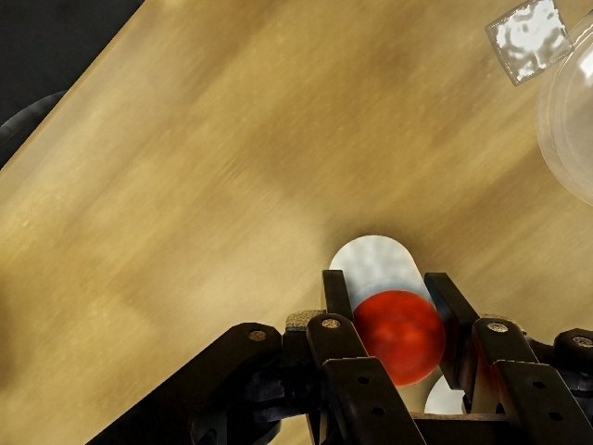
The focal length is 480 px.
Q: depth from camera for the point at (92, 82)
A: approximately 181 mm
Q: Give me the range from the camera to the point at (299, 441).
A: approximately 228 mm
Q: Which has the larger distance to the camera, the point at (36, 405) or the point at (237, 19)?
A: the point at (36, 405)
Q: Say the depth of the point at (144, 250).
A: approximately 200 mm
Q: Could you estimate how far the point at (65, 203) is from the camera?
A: approximately 194 mm
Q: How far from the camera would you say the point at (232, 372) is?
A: approximately 100 mm
